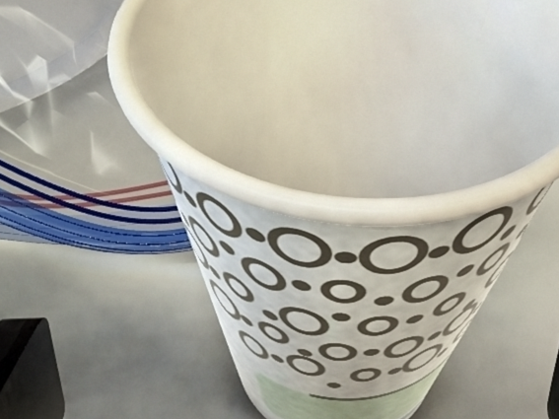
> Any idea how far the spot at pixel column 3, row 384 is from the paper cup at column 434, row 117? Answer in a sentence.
The spot at pixel column 3, row 384 and the paper cup at column 434, row 117 are 11.8 cm apart.
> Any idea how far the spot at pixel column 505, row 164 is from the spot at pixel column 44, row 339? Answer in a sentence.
The spot at pixel column 505, row 164 and the spot at pixel column 44, row 339 are 10.3 cm apart.
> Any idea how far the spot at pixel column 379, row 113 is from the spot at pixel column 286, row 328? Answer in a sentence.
The spot at pixel column 379, row 113 and the spot at pixel column 286, row 328 are 7.3 cm apart.
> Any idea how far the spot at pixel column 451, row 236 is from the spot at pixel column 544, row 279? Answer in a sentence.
The spot at pixel column 451, row 236 and the spot at pixel column 544, row 279 are 13.5 cm apart.
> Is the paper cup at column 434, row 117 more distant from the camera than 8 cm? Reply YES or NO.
YES
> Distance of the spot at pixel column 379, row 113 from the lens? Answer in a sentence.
From the lens, the spot at pixel column 379, row 113 is about 17.9 cm away.
